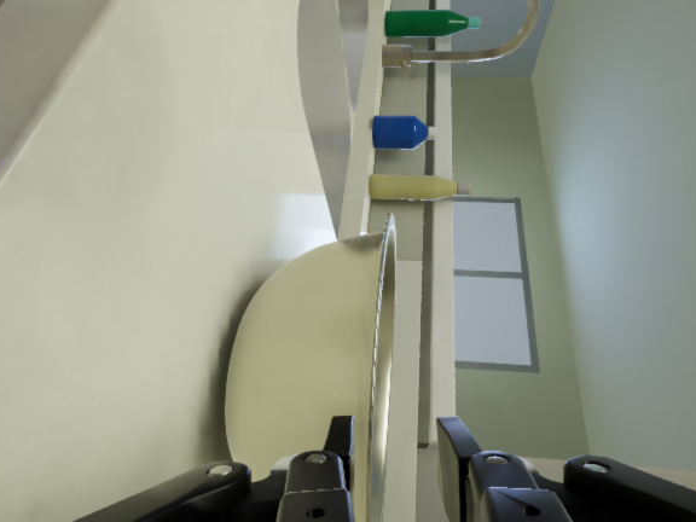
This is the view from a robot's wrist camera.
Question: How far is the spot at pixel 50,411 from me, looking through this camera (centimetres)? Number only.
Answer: 11.2

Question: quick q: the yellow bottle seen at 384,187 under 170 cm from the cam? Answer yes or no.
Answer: yes

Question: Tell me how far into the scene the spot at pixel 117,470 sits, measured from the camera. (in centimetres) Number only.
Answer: 13.8

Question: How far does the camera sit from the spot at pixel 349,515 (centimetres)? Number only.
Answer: 6.2

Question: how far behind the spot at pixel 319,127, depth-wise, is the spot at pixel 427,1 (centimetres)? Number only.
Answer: 37.3

